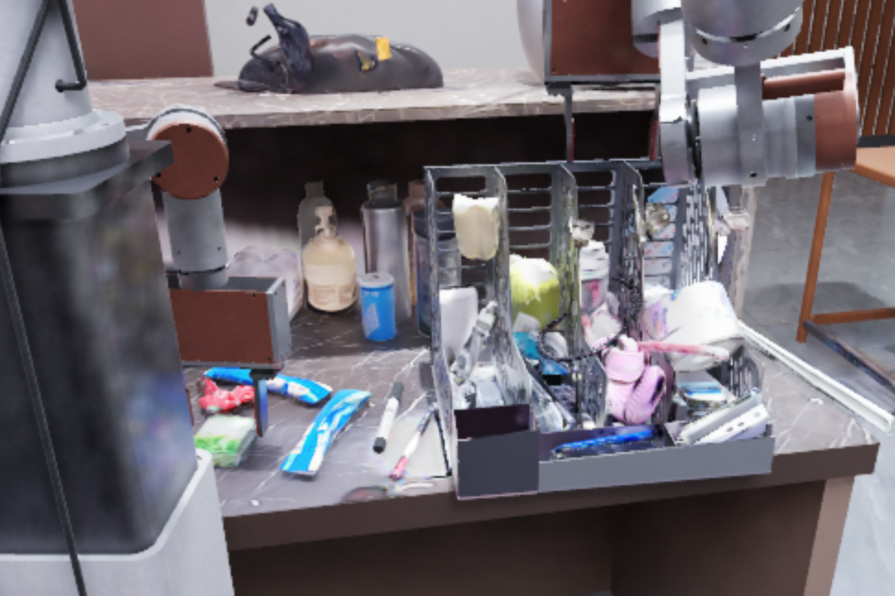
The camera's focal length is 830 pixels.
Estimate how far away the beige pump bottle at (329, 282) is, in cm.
122.8
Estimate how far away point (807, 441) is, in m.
0.910
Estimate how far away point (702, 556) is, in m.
1.307
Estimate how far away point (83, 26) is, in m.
1.204
